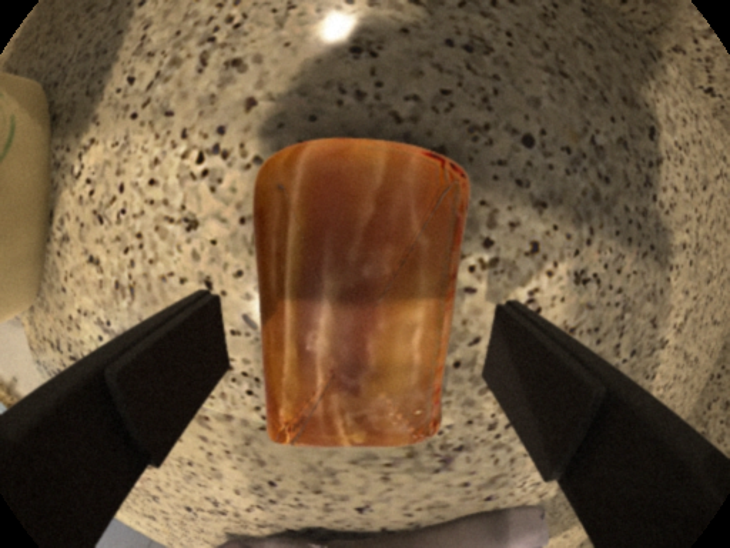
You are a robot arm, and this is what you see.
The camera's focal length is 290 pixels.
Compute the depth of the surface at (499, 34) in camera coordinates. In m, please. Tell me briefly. Depth: 0.080 metres.
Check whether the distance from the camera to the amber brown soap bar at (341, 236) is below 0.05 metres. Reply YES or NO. NO
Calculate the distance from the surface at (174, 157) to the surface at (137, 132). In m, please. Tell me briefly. Close to 0.027 metres.
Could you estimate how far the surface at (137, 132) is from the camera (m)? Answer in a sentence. I'd say 0.088 metres.
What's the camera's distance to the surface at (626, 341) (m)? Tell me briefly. Approximately 0.113 metres.
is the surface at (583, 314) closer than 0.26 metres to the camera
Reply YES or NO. YES
